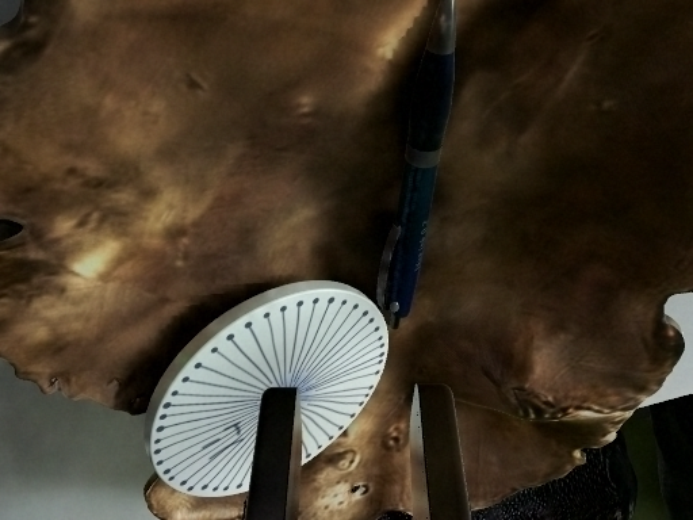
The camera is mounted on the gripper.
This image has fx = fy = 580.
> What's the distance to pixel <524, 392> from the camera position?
Approximately 246 millimeters.
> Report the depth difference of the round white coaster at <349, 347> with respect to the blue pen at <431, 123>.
67 millimeters more distance.
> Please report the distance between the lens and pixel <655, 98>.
Estimated at 160 millimeters.
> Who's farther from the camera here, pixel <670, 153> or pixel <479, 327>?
Pixel <479, 327> is farther.
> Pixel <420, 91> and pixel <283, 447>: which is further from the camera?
Pixel <420, 91> is farther.
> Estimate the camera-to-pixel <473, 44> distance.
That's 157 millimeters.
